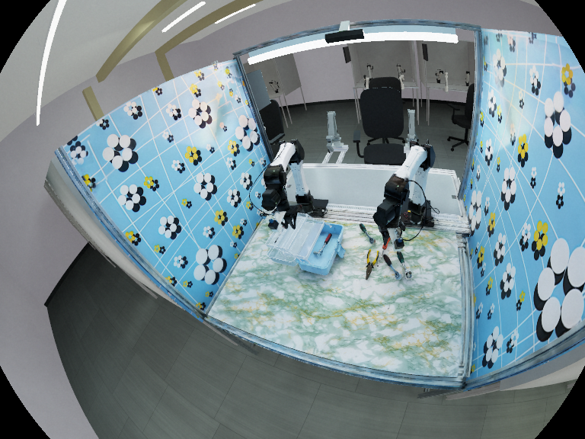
Estimate the distance from the camera to the light blue tool box seen at <312, 239>. I need it in centimetres.
=> 105.9 cm
Can you measure the light blue tool box seen at <312, 239> to the spot at pixel <203, 392> in centimetres?
=> 147.5 cm
Can you tell how far the spot at pixel <279, 165> is from the camera in centimetres?
=> 88.4 cm
The spot at pixel <203, 392> or the spot at pixel <341, 321>, farther from camera?
=> The spot at pixel <203, 392>
Say which is nearer to the lens: the spot at pixel <245, 385> or the spot at pixel <359, 347>.
=> The spot at pixel <359, 347>
